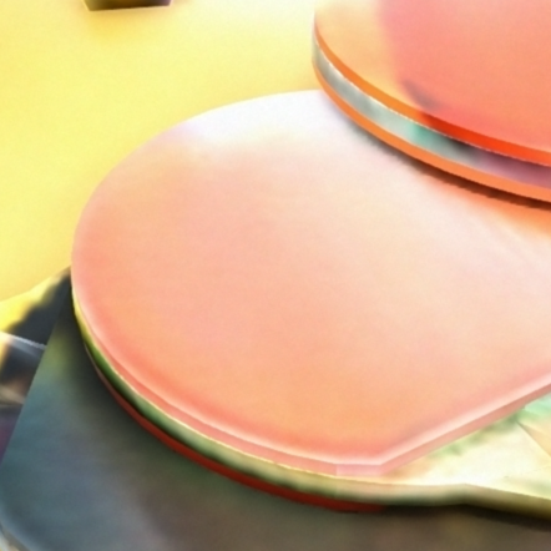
[request] From where this photo was taken, how far away is the spot at (330,241)?
[reply] about 37cm
[request] From where this photo was taken, how far away is the spot at (80,466)?
[reply] about 33cm
[request] From where this photo was taken, how far away is the spot at (486,436)?
[reply] about 32cm
